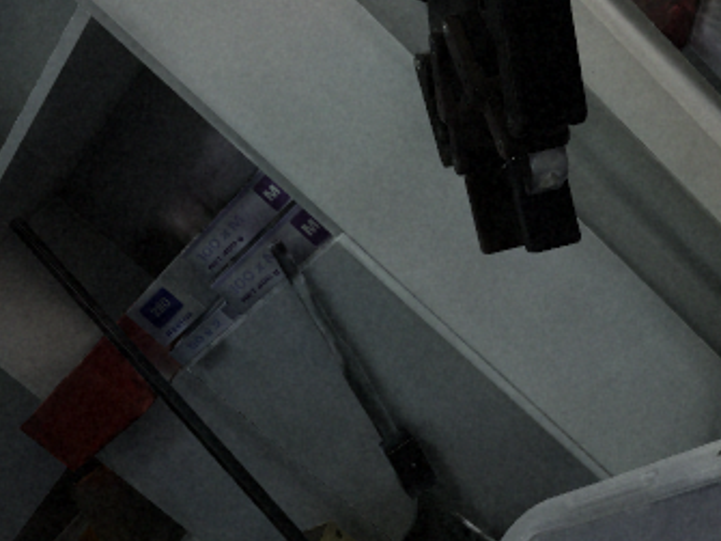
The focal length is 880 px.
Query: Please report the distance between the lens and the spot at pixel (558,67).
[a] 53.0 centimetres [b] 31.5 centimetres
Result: b
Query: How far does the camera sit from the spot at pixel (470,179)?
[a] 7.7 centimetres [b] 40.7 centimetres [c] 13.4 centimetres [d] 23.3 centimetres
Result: b
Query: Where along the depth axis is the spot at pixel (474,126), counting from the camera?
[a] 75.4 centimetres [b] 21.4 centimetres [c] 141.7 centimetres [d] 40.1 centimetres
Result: d
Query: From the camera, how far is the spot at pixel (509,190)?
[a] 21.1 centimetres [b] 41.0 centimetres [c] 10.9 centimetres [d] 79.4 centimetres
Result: b
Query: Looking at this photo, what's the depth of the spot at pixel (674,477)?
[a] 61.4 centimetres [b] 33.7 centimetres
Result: a
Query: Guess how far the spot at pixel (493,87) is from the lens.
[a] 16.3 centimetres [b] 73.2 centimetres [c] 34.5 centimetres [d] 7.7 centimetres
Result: c
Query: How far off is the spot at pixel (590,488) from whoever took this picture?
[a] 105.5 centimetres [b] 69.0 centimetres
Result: b
